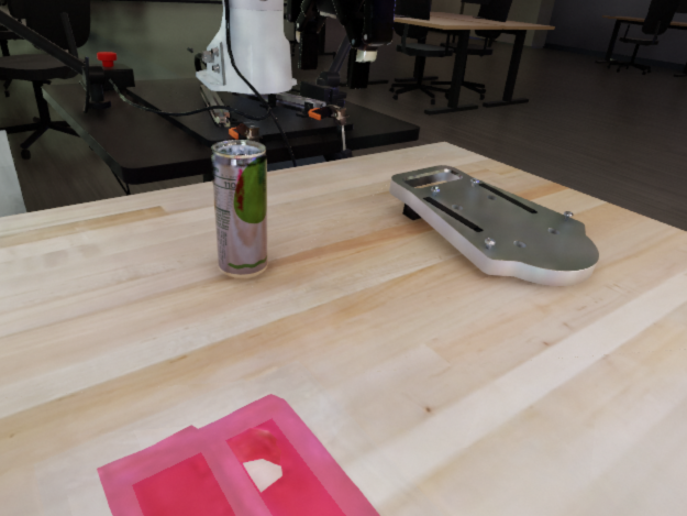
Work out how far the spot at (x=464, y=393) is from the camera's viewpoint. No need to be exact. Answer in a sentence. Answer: By my estimate, the spot at (x=464, y=393) is 41 centimeters from the camera.
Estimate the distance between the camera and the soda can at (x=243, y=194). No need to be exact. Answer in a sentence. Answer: The camera sees the soda can at (x=243, y=194) at a depth of 48 centimeters.
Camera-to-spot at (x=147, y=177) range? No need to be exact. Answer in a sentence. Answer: From the lens, the spot at (x=147, y=177) is about 75 centimeters away.
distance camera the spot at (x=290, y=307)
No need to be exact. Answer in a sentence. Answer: The photo places the spot at (x=290, y=307) at a depth of 50 centimeters.
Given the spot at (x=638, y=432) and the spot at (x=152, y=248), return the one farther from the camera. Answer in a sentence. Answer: Ranking the spot at (x=638, y=432) and the spot at (x=152, y=248) by depth, the farther comes out as the spot at (x=152, y=248).
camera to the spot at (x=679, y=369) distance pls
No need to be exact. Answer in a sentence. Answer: The range from the camera to the spot at (x=679, y=369) is 45 centimeters.
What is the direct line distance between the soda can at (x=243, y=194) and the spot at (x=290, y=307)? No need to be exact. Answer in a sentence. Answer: The real-world distance between the soda can at (x=243, y=194) and the spot at (x=290, y=307) is approximately 12 centimeters.
